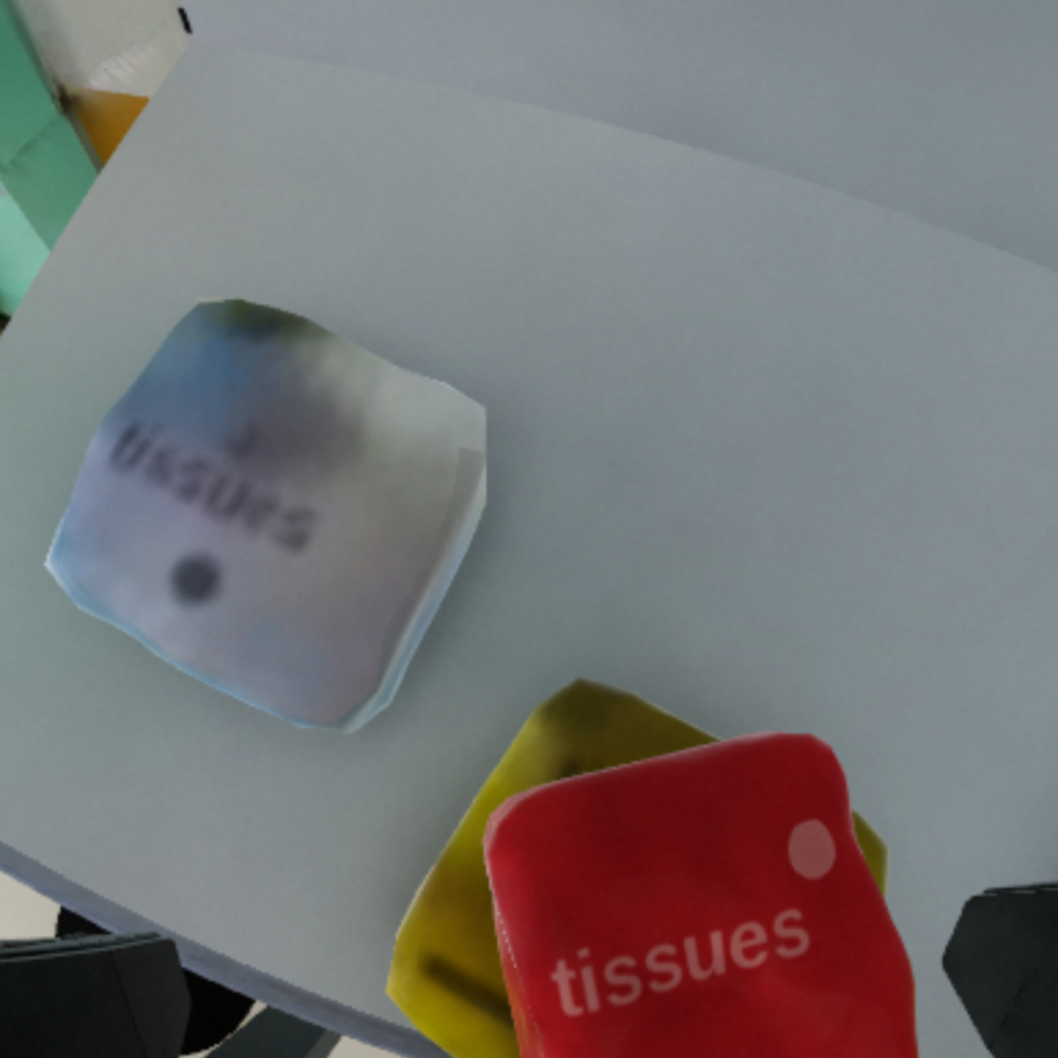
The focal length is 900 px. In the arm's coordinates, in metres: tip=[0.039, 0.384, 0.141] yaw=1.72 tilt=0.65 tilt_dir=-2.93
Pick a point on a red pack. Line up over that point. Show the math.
Red pack: pixel (663, 1051)
Going straight down, the gripper lands at: (555, 882)
Offset right in the image ≈ 0.019 m
Offset up in the image ≈ -0.032 m
Image right, in the arm's axes = (cos(yaw), sin(yaw)) = (cos(1.72), sin(1.72)) = (-0.149, 0.989)
Image up, in the arm's axes = (-sin(yaw), cos(yaw)) = (-0.989, -0.149)
Move = offset right * image right + offset up * image up = 0.019 * (-0.149, 0.989) + (-0.032) * (-0.989, -0.149) = (0.029, 0.024) m
Target = tip + move = (0.039, 0.384) + (0.029, 0.024) = (0.068, 0.408) m
Length of the move = sqrt(0.029^2 + 0.024^2) = 0.038 m
Lined up before moving (within 0.02 m)? 0.038 >= 0.02, so no
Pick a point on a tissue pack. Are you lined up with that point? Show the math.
Tissue pack: pixel (292, 479)
Going straight down, the gripper lands at: (555, 882)
Offset right in the image ≈ -0.061 m
Offset up in the image ≈ 0.096 m
Image right, in the arm's axes = (cos(yaw), sin(yaw)) = (cos(1.72), sin(1.72)) = (-0.149, 0.989)
Image up, in the arm's axes = (-sin(yaw), cos(yaw)) = (-0.989, -0.149)
Move = offset right * image right + offset up * image up = -0.061 * (-0.149, 0.989) + 0.096 * (-0.989, -0.149) = (-0.086, -0.075) m
Target = tip + move = (0.039, 0.384) + (-0.086, -0.075) = (-0.047, 0.309) m
Length of the move = sqrt((-0.086)^2 + (-0.075)^2) = 0.114 m
Lined up (within 0.02 m)? 0.114 >= 0.02, so no
